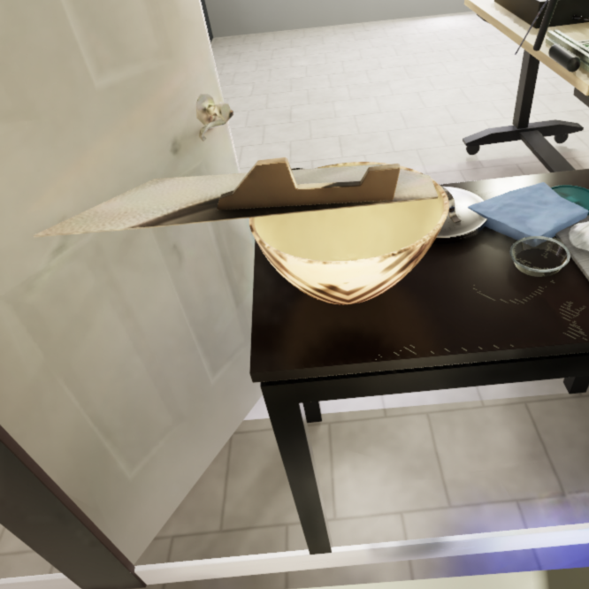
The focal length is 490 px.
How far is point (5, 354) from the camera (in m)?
0.807
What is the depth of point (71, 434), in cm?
96.5
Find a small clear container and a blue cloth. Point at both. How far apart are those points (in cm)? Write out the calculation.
Small clear container: pixel (529, 261), depth ≈ 85.3 cm
Blue cloth: pixel (504, 213), depth ≈ 92.0 cm
Offset in the image plane ≈ 9.9 cm
Depth offset = 92.0 − 85.3 = 6.7 cm
Distance = √(offset in the image plane² + depth offset²) = √(9.9² + 6.7²) = 12.0 cm
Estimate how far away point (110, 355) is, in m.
1.007
